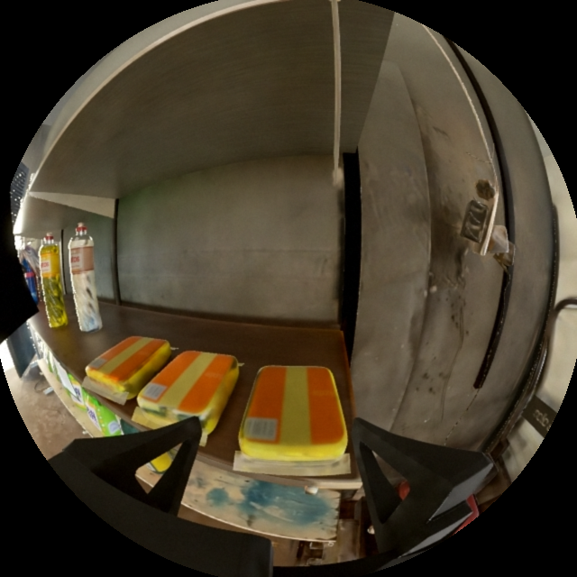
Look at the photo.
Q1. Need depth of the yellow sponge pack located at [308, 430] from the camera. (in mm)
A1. 124 mm

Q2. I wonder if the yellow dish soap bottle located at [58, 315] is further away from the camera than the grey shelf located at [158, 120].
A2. Yes

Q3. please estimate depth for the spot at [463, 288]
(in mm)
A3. 336 mm

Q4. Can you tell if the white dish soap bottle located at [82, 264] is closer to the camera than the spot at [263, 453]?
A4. No

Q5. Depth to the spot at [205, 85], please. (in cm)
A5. 12.8 cm

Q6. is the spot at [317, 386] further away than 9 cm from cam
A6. Yes

